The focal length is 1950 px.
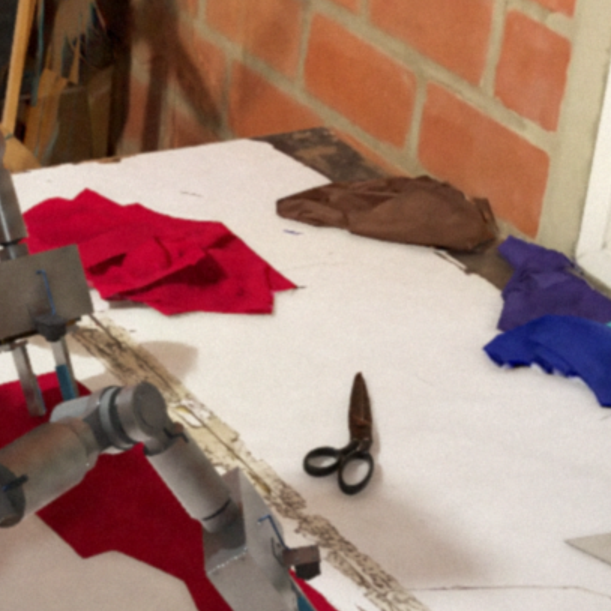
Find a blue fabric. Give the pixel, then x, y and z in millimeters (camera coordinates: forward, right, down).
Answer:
(604, 356), at (2418, 370, 63)

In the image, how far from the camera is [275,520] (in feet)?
6.139

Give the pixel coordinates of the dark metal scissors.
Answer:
(359, 425)

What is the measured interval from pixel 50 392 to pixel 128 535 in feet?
0.990

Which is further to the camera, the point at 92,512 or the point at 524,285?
the point at 524,285

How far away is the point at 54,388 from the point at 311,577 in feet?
1.850

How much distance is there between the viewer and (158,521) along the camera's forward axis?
6.710ft

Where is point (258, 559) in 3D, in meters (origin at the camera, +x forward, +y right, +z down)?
(1.744, -0.041, 0.226)

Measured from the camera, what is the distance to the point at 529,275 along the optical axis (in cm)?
260.5

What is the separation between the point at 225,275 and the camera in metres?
2.540

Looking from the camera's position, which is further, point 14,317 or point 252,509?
point 14,317

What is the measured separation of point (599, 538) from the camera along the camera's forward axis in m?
2.098

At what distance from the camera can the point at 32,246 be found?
258.6 centimetres

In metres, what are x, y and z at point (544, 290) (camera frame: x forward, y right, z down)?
(2.585, 0.316, -0.020)

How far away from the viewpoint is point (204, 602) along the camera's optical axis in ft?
6.319

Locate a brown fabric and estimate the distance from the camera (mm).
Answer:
(383, 206), 2787 mm

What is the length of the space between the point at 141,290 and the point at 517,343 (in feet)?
1.566

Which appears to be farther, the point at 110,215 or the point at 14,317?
the point at 110,215

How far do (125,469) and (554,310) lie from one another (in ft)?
2.331

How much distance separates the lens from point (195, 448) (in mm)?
1747
